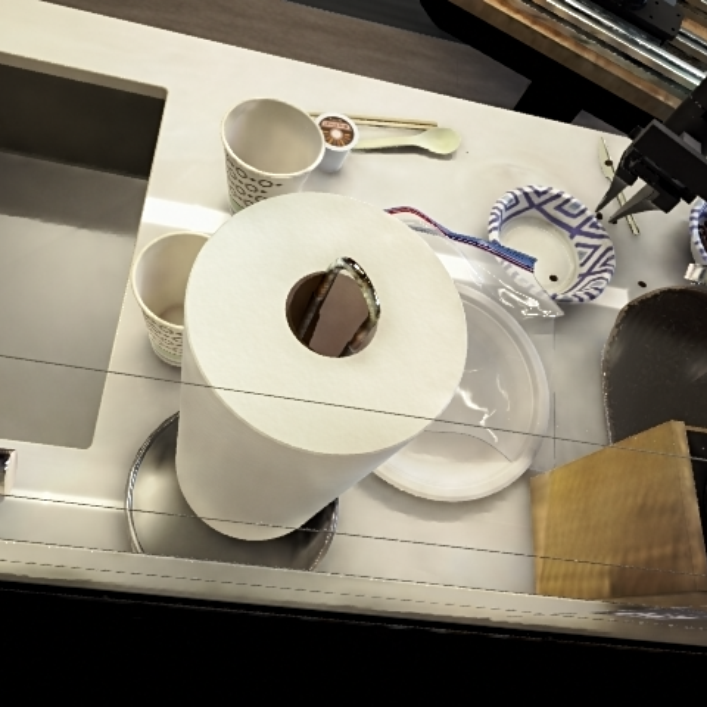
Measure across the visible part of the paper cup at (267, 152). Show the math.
True span ≈ 9.3 cm
Endpoints: (225, 158), (325, 146)
Span in pixels = √((325 − 225)² + (158 − 146)²) = 101 px
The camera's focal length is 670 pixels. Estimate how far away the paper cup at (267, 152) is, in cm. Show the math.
Depth = focal length × true span / span in pixels = 670 × 9.3 / 101 = 61.7 cm
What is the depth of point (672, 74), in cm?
105.4
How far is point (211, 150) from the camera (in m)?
0.728
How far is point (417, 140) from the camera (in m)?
0.786
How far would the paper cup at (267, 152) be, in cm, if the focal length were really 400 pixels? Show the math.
Depth = focal length × true span / span in pixels = 400 × 9.3 / 101 = 36.8 cm
